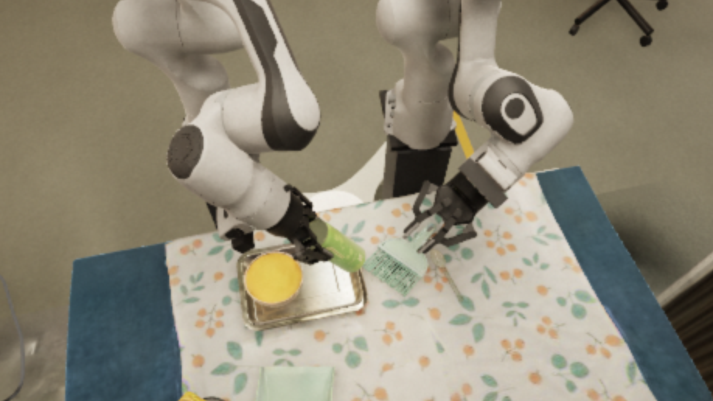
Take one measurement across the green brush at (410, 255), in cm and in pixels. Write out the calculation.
Actual span ≈ 10.7 cm
Edges: (389, 238), (426, 268)
Span in the image = √((426 − 389)² + (268 − 238)²) = 48 px
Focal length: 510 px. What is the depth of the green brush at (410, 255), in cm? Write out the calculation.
Depth = focal length × actual span / span in the image = 510 × 10.7 / 48 = 113.7 cm
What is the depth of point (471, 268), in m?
1.097
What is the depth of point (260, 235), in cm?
112.6
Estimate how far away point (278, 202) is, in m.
0.753
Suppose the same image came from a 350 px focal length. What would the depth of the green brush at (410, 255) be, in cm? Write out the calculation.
Depth = focal length × actual span / span in the image = 350 × 10.7 / 48 = 78.0 cm
